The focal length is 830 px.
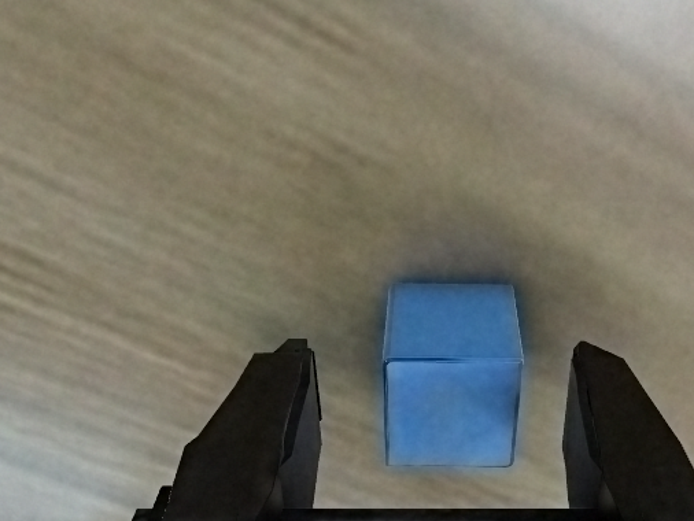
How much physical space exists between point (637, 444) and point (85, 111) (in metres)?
0.12

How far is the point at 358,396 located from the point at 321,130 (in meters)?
0.07

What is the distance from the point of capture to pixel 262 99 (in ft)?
0.56

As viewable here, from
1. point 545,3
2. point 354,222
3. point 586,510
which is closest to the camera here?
point 586,510

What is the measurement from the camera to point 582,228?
17.6 cm

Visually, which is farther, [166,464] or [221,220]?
[166,464]

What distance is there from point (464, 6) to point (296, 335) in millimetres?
84

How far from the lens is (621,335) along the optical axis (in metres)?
0.19

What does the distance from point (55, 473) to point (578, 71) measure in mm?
169

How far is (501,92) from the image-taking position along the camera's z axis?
16.3cm

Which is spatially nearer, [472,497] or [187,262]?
[187,262]

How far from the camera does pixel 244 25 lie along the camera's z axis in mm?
163

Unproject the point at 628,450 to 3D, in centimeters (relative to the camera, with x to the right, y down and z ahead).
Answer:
(4.7, 3.2, 13.1)

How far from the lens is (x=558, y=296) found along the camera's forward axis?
0.606 ft

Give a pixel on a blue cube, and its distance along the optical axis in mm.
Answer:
[431,347], 164 mm

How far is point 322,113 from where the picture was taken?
169mm

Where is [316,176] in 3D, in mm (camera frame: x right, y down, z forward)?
(-6, -17, 176)

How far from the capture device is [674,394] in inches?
7.68
